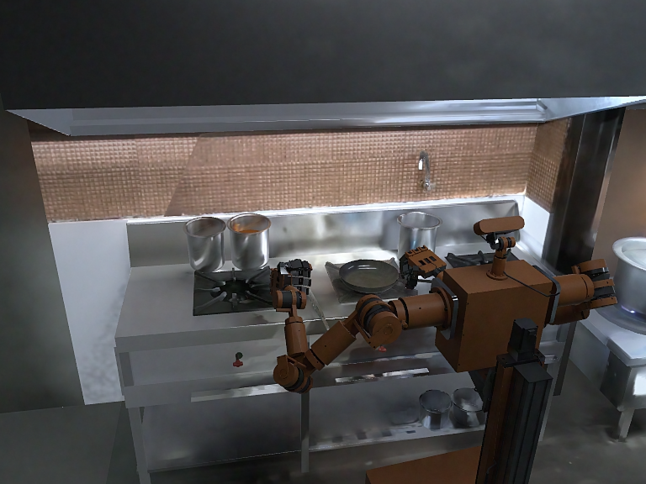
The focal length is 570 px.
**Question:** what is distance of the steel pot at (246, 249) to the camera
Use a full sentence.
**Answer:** The estimated depth of the steel pot at (246, 249) from the camera is 2.72 m.

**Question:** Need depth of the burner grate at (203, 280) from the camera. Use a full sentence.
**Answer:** From the viewpoint of this photo, the burner grate at (203, 280) is 2.71 m away.

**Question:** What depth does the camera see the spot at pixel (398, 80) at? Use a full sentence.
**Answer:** In camera coordinates, the spot at pixel (398, 80) has a depth of 1.92 m.

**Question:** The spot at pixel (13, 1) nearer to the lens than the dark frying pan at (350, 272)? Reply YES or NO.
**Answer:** YES.

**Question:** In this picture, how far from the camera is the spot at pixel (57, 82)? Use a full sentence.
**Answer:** The distance from the camera to the spot at pixel (57, 82) is 1.73 m.

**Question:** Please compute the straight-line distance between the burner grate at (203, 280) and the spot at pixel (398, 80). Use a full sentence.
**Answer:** From the burner grate at (203, 280) to the spot at pixel (398, 80) it is 1.35 m.

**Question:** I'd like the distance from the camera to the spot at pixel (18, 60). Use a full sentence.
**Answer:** The z-distance from the camera to the spot at pixel (18, 60) is 1.69 m.

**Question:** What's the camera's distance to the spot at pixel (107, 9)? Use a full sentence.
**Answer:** The photo places the spot at pixel (107, 9) at a depth of 1.67 m.

